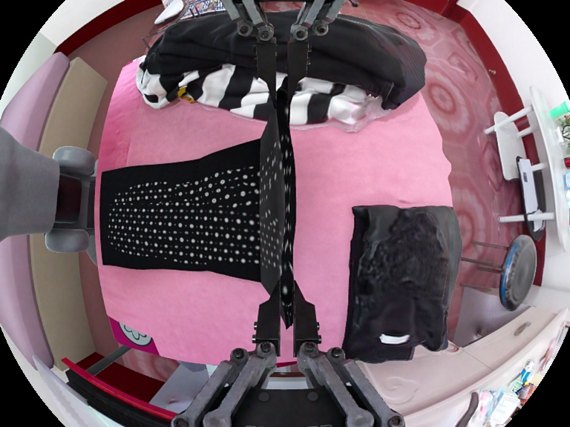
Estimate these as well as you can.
From this vantage point, how far off is the black garment at (346, 55)? A rough figure will do.
11 inches
I want to know how far the round stool at (513, 275) is from the camera. A rough figure will do.
18 inches
distance the folded dark garment at (407, 290) and the black garment at (346, 55)
A rough figure will do.
16 inches
Which is farther away in this picture, the point at (487, 336) or the long red strip at (156, 413)?
the point at (487, 336)
What's the camera depth reading for the black dress at (232, 191)? A rough figure will do.
13 inches
